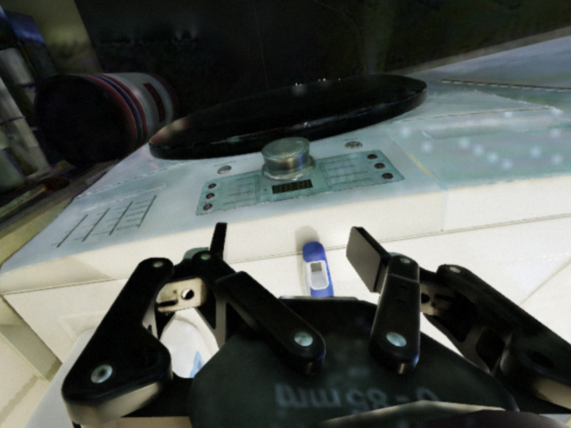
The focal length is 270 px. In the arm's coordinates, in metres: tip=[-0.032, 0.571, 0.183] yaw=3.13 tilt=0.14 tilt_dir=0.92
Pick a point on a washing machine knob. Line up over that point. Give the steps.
Washing machine knob: pixel (296, 155)
Spot straight below the gripper: (278, 169)
Offset right in the picture: about 0.017 m
Offset up in the picture: about 0.017 m
Picture right, in the arm's axes = (cos(yaw), sin(yaw)) = (cos(3.13), sin(3.13)) = (-1.000, 0.012)
Picture up, in the arm's axes = (-sin(yaw), cos(yaw)) = (-0.012, -1.000)
Move = offset right * picture right + offset up * picture up = 0.017 * (-1.000, 0.012) + 0.017 * (-0.012, -1.000) = (-0.017, -0.017) m
New position = tip + move = (-0.032, 0.571) + (-0.017, -0.017) = (-0.049, 0.554) m
Distance to move = sqrt((-0.017)^2 + (-0.017)^2) = 0.024 m
Lined up to begin with (within 0.02 m)? 0.024 >= 0.02, so no
